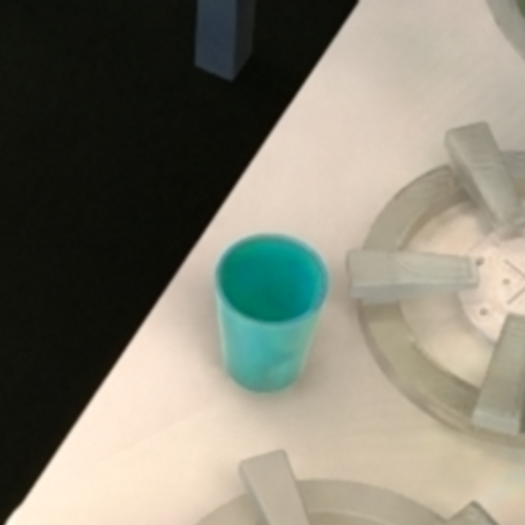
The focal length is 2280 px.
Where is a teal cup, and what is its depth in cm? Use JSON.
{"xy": [263, 289], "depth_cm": 84.6}
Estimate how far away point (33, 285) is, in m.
1.482
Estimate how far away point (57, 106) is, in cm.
156.4
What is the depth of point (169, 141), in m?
1.545
